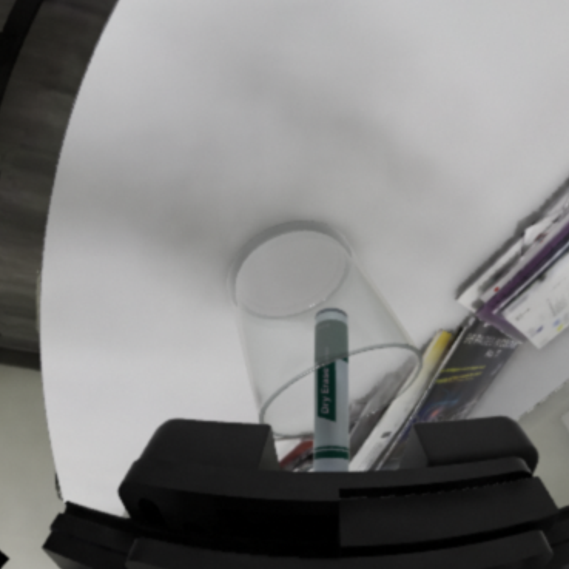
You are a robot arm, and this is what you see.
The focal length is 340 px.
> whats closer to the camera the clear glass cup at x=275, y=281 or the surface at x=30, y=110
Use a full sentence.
Comparing the clear glass cup at x=275, y=281 and the surface at x=30, y=110, the smaller distance from the camera belongs to the clear glass cup at x=275, y=281.
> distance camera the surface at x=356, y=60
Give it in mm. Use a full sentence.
The camera is separated from the surface at x=356, y=60 by 128 millimetres.
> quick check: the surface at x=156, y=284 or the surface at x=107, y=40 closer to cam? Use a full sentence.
Looking at the surface at x=156, y=284 and the surface at x=107, y=40, what sits nearer the lens is the surface at x=107, y=40.
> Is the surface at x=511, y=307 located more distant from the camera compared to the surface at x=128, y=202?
Yes.
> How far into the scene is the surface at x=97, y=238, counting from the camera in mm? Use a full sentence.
The range from the camera to the surface at x=97, y=238 is 155 millimetres.
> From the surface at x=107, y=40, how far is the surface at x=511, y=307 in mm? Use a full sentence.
The distance of the surface at x=107, y=40 from the surface at x=511, y=307 is about 331 millimetres.
